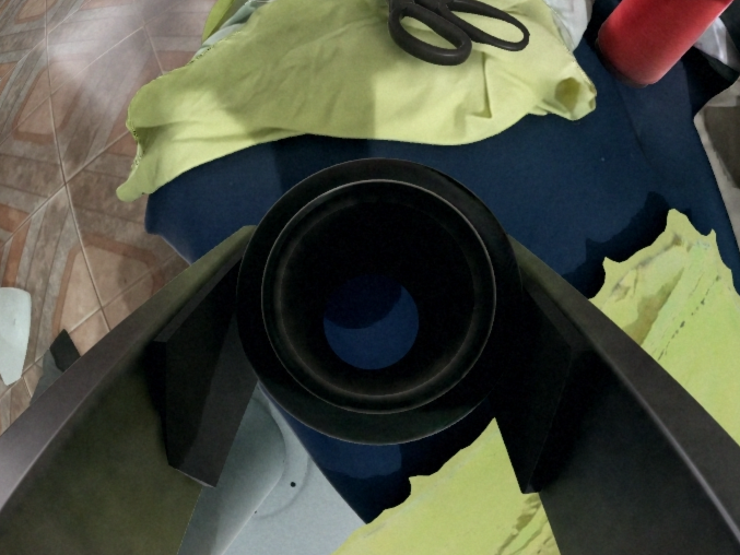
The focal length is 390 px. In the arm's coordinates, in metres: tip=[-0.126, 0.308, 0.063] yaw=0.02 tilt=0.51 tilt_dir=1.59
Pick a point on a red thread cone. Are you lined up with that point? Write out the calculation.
Red thread cone: pixel (644, 23)
Where the gripper would land: (373, 307)
Offset right in the picture ≈ 0.158 m
Offset up in the picture ≈ 0.164 m
Picture right, in the arm's axes = (cos(yaw), sin(yaw)) = (cos(0.02), sin(0.02)) = (1.000, 0.020)
Picture up, in the arm's axes = (-sin(yaw), cos(yaw)) = (-0.020, 1.000)
Move = offset right × picture right + offset up × picture up = 0.158 × (1.000, 0.020) + 0.164 × (-0.020, 1.000) = (0.155, 0.167) m
Goal = tip + move = (-0.126, 0.308) + (0.155, 0.167) = (0.029, 0.475) m
Length of the move = √(0.155² + 0.167²) = 0.228 m
Lined up (within 0.02 m)? 0.228 ≥ 0.02, so no
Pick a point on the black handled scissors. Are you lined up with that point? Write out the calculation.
Black handled scissors: pixel (460, 36)
Where the gripper would land: (373, 307)
Offset right in the picture ≈ 0.044 m
Offset up in the picture ≈ 0.143 m
Picture right, in the arm's axes = (cos(yaw), sin(yaw)) = (cos(0.02), sin(0.02)) = (1.000, 0.020)
Picture up, in the arm's axes = (-sin(yaw), cos(yaw)) = (-0.020, 1.000)
Move = offset right × picture right + offset up × picture up = 0.044 × (1.000, 0.020) + 0.143 × (-0.020, 1.000) = (0.041, 0.144) m
Goal = tip + move = (-0.126, 0.308) + (0.041, 0.144) = (-0.085, 0.452) m
Length of the move = √(0.041² + 0.144²) = 0.150 m
Lined up (within 0.02 m)? 0.150 ≥ 0.02, so no
